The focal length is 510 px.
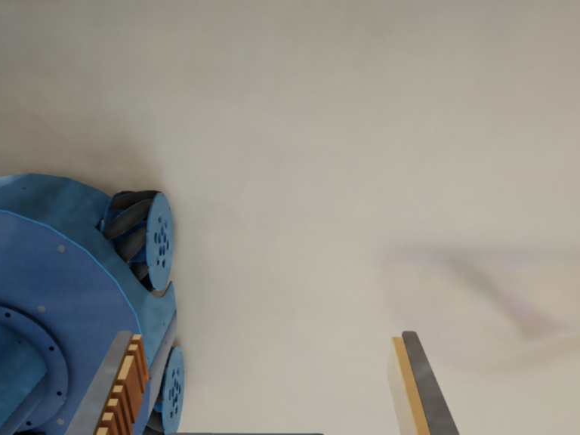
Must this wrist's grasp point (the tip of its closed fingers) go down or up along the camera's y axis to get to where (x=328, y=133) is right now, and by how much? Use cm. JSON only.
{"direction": "up", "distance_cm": 20.3}

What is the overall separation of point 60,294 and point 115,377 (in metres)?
0.76

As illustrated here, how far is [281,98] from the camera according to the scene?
3.210ft

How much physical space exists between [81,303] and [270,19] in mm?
594

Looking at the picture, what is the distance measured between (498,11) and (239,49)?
47.5 centimetres

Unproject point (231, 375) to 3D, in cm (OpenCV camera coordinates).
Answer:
(-13.4, 36.3, 117.2)

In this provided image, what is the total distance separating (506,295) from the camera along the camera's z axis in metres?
1.11

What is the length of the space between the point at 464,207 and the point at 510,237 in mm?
123

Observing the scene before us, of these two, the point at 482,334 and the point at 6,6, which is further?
the point at 482,334

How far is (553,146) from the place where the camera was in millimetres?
1005

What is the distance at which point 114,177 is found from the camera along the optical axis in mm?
1028

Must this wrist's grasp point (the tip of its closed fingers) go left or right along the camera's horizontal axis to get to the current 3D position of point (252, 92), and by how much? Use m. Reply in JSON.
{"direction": "left", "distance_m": 0.065}

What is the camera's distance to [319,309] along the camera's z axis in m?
1.12

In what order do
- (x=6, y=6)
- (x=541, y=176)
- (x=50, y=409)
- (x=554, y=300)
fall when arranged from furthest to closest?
(x=554, y=300)
(x=541, y=176)
(x=6, y=6)
(x=50, y=409)

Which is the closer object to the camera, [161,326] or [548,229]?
[161,326]

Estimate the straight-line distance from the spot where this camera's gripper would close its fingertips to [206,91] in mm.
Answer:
890

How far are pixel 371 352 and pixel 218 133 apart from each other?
1.932 feet

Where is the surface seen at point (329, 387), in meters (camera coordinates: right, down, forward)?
(0.091, 0.393, 1.181)

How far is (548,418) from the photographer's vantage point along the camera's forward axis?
1.20 meters

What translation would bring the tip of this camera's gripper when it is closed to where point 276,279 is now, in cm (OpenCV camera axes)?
(-2.4, 9.4, 95.2)

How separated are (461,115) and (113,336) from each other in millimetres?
747

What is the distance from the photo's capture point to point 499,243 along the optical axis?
106.8 centimetres

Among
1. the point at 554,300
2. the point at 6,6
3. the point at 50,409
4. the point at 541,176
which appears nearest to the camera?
the point at 50,409

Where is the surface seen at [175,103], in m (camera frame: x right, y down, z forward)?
(-0.220, -0.219, 0.982)

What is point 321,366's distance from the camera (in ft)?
3.82

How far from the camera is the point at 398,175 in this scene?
1024 mm

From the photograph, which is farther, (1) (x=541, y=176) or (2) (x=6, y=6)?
(1) (x=541, y=176)
